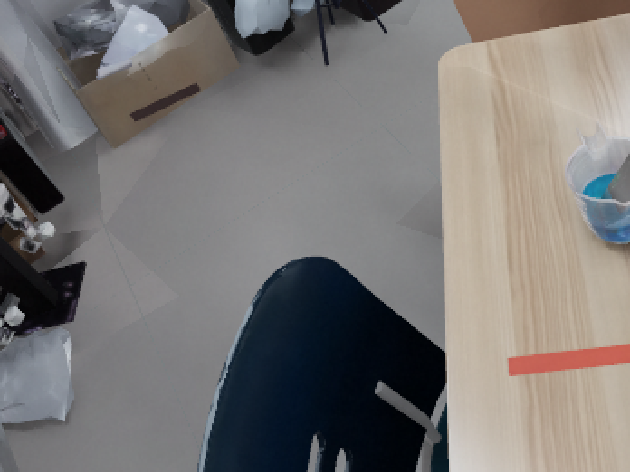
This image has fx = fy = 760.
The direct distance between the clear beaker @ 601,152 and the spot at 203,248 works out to 5ft.
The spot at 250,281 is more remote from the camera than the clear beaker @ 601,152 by 4ft.
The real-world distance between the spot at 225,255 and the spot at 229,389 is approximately 4ft.
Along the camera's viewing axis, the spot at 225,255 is 7ft out.
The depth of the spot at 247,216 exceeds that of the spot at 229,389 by 4ft.
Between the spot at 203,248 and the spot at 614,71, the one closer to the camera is the spot at 614,71.
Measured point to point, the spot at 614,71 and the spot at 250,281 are 4ft apart.
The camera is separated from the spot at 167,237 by 7ft.
